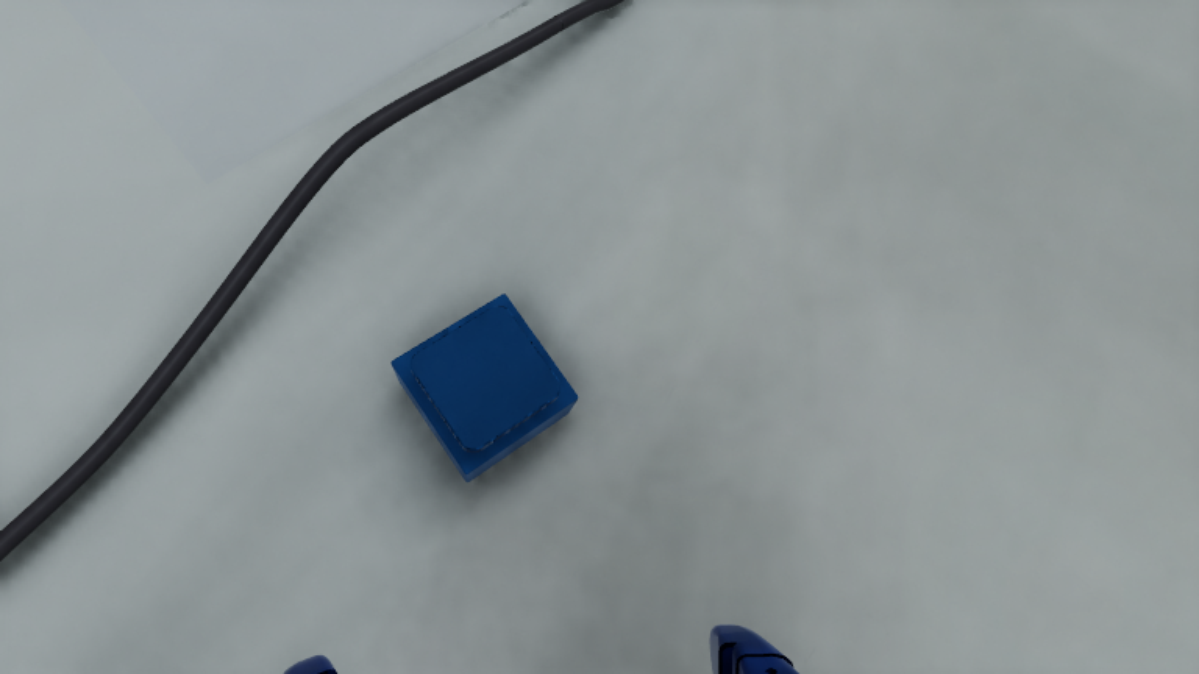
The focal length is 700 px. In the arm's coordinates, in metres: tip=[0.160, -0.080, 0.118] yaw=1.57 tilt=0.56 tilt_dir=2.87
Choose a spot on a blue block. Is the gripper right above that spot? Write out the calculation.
Blue block: pixel (478, 383)
Where the gripper would land: (583, 612)
Error right in the image ≈ -0.028 m
Error up in the image ≈ 0.051 m
Image right, in the arm's axes = (cos(yaw), sin(yaw)) = (cos(1.57), sin(1.57)) = (0.001, 1.000)
Image up, in the arm's axes = (-sin(yaw), cos(yaw)) = (-1.000, 0.001)
Move = error right × image right + error up × image up = -0.028 × (0.001, 1.000) + 0.051 × (-1.000, 0.001) = (-0.051, -0.028) m
Goal = tip + move = (0.160, -0.080) + (-0.051, -0.028) = (0.109, -0.108) m
Length of the move = √((-0.051)² + (-0.028)²) = 0.058 m
Lined up (within 0.02 m)? 0.058 ≥ 0.02, so no
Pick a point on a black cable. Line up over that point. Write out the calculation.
Black cable: pixel (91, 461)
Where the gripper would land: (583, 612)
Error right in the image ≈ -0.111 m
Error up in the image ≈ 0.033 m
Image right, in the arm's axes = (cos(yaw), sin(yaw)) = (cos(1.57), sin(1.57)) = (0.001, 1.000)
Image up, in the arm's axes = (-sin(yaw), cos(yaw)) = (-1.000, 0.001)
Move = error right × image right + error up × image up = -0.111 × (0.001, 1.000) + 0.033 × (-1.000, 0.001) = (-0.033, -0.111) m
Goal = tip + move = (0.160, -0.080) + (-0.033, -0.111) = (0.127, -0.191) m
Length of the move = √((-0.033)² + (-0.111)²) = 0.116 m
Lined up before the move (within 0.02 m)? 0.116 ≥ 0.02, so no
